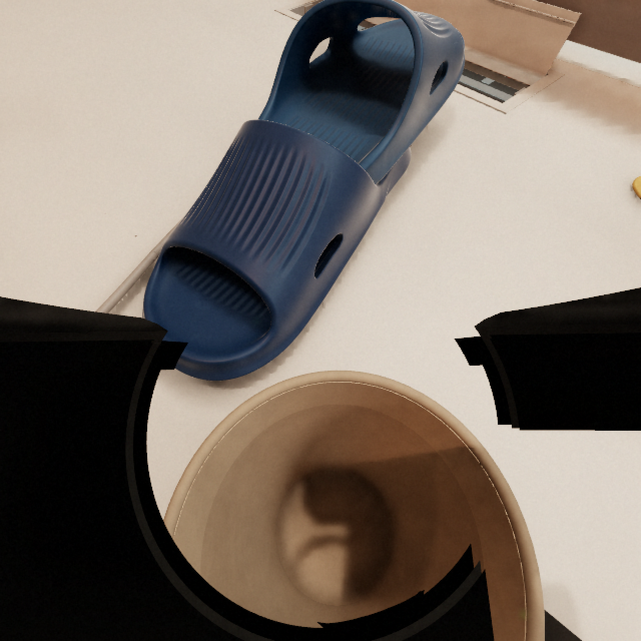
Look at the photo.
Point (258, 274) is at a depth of 0.174 m.
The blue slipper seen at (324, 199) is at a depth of 0.184 m.
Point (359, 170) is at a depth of 0.195 m.
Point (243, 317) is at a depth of 0.197 m.
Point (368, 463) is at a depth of 0.145 m.
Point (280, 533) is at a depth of 0.153 m.
